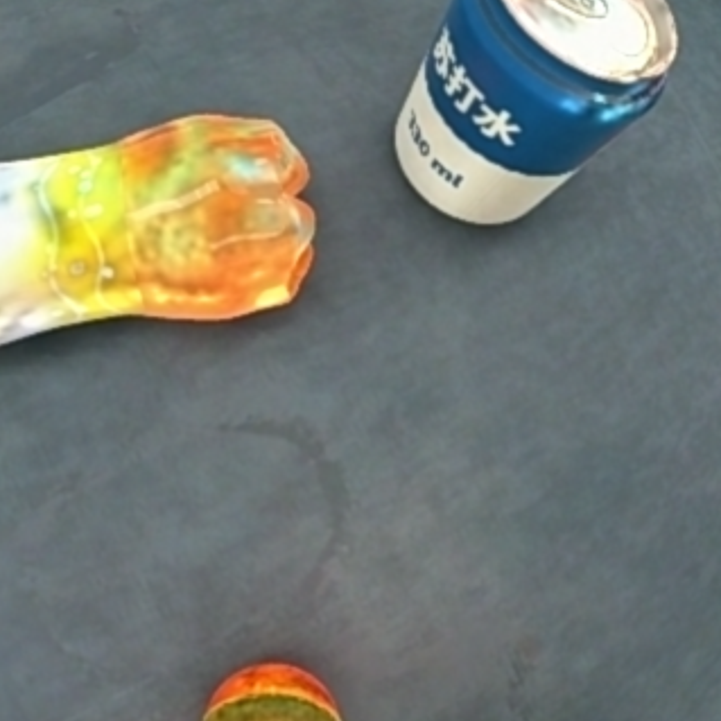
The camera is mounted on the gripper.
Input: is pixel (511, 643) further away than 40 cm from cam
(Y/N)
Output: N.
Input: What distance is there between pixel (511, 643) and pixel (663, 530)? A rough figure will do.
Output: 8 cm.
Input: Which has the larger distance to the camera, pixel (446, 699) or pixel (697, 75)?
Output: Pixel (697, 75).
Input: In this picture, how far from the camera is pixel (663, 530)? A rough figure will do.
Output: 25 cm.
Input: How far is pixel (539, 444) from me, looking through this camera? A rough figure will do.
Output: 25 cm.
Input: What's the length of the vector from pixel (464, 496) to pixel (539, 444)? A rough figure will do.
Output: 4 cm.
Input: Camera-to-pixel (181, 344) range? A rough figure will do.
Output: 23 cm.
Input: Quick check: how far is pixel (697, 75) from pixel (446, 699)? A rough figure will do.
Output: 33 cm.
